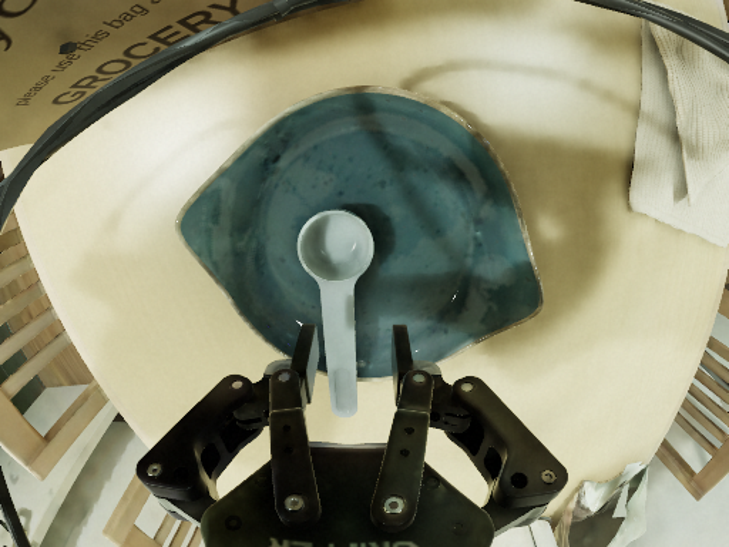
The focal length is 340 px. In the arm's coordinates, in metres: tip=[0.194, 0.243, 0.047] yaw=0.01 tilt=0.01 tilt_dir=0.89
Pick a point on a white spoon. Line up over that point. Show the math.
White spoon: pixel (333, 249)
Where the gripper would land: (355, 290)
Gap right in the image ≈ -0.013 m
Gap up in the image ≈ 0.030 m
Image right, in the arm's axes = (cos(yaw), sin(yaw)) = (cos(0.01), sin(0.01)) = (1.000, 0.010)
Image up, in the arm's axes = (-sin(yaw), cos(yaw)) = (-0.010, 1.000)
Move = gap right × image right + gap up × image up = -0.013 × (1.000, 0.010) + 0.030 × (-0.010, 1.000) = (-0.013, 0.030) m
New position = tip + move = (0.194, 0.243) + (-0.013, 0.030) = (0.181, 0.273) m
Distance to move = √((-0.013)² + 0.030²) = 0.033 m
Lined up to begin with (within 0.02 m)? 0.033 ≥ 0.02, so no
